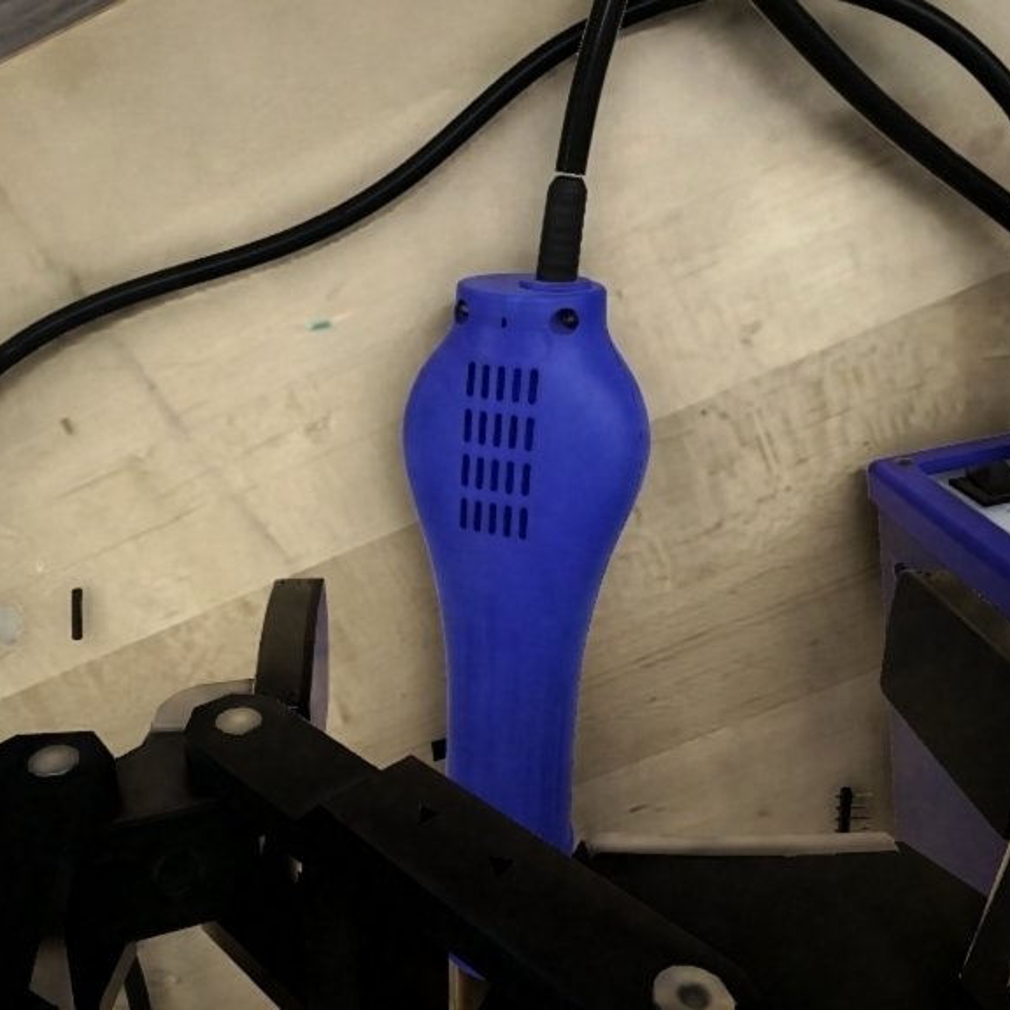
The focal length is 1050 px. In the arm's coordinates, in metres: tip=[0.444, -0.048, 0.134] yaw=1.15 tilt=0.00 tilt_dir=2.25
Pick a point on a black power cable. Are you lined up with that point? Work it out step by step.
Black power cable: at (879, 102)
Where the gripper would land: (545, 487)
Error right in the picture ≈ 0.071 m
Error up in the picture ≈ 0.077 m
Picture right, in the arm's axes = (cos(yaw), sin(yaw)) = (cos(1.15), sin(1.15)) = (0.408, 0.913)
Picture up, in the arm's axes = (-sin(yaw), cos(yaw)) = (-0.913, 0.408)
Move = error right · picture right + error up · picture up = 0.071 · (0.408, 0.913) + 0.077 · (-0.913, 0.408) = (-0.041, 0.096) m
Goal = tip + move = (0.444, -0.048) + (-0.041, 0.096) = (0.403, 0.048) m
Distance to move = √((-0.041)² + 0.096²) = 0.104 m
Lined up (within 0.02 m)? 0.104 ≥ 0.02, so no
